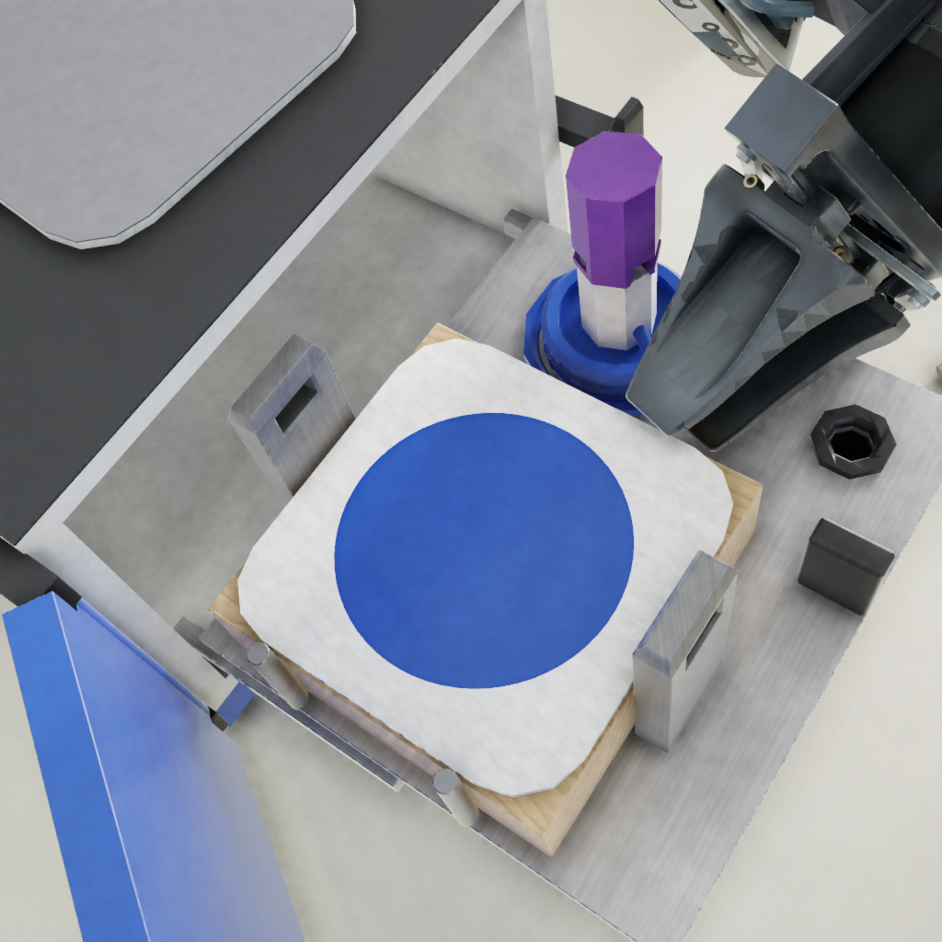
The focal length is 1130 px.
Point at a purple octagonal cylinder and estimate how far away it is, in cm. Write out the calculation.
Position in the image: (626, 182)
Endpoints: (614, 131), (614, 286)
Span in pixels = 286 - 131 = 155 px
Real span: about 4.9 cm
Distance from the camera = focal length * real span / span in pixels = 1130 * 4.9 / 155 = 35.7 cm
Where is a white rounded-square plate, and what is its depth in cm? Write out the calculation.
Position in the image: (507, 518)
Endpoints: (375, 718), (592, 397)
Span in pixels = sqrt((592 - 375)^2 + (718 - 397)^2) = 387 px
Real span: about 12.2 cm
Distance from the camera = focal length * real span / span in pixels = 1130 * 12.2 / 387 = 35.6 cm
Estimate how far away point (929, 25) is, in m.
0.309
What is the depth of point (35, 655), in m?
0.267
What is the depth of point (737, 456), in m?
0.389
